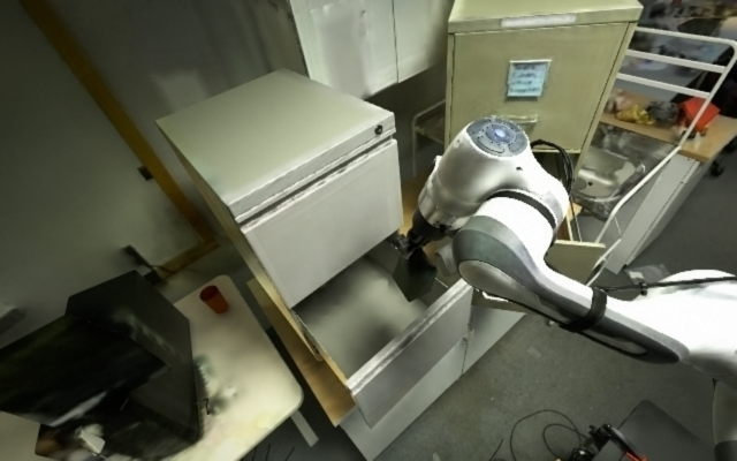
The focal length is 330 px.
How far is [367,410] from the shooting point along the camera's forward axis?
765mm

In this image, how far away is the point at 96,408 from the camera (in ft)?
2.74

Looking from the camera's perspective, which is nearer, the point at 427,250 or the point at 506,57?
the point at 506,57

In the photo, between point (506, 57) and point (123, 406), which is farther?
point (123, 406)

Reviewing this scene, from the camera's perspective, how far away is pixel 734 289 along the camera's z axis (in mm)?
341

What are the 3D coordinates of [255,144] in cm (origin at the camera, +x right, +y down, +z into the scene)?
(-23.0, -17.4, 66.7)

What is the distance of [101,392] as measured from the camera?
81.3 centimetres

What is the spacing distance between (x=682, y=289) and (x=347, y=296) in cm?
89.0

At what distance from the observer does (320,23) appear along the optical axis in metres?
1.00

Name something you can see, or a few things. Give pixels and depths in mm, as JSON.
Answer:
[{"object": "red tumbler", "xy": [215, 302], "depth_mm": 1376}, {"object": "paper note", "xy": [519, 82], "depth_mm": 805}, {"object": "light grey filing cabinet", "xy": [281, 196], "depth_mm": 603}]

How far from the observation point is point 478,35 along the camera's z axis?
0.76m

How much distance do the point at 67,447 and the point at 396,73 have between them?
1.51 metres

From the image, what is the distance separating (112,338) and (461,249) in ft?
2.72

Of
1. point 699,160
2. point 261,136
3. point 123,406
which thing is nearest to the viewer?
point 261,136

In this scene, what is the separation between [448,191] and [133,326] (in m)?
1.07

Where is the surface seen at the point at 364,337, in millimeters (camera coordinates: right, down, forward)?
(-12, 329, 1016)

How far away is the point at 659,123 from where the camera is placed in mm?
1646

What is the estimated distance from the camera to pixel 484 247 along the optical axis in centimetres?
36.4
